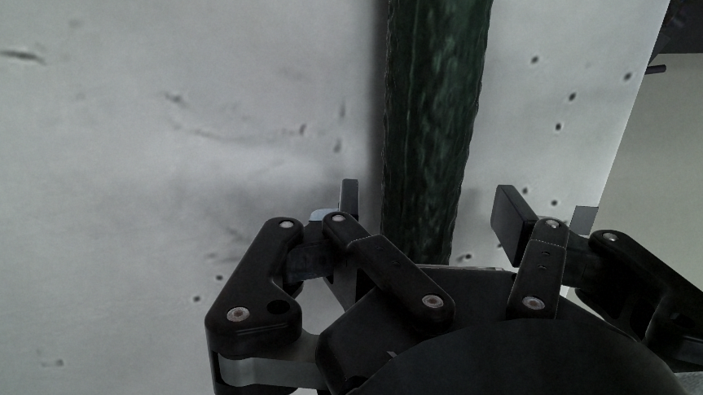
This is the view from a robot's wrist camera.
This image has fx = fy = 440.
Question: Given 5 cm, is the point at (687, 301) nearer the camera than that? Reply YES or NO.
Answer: NO.

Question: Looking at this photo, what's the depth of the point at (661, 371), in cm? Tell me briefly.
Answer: 7.2 cm, roughly.

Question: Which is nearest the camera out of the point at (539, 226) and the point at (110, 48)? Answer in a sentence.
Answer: That's the point at (539, 226).

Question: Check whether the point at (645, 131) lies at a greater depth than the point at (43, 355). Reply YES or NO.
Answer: YES.

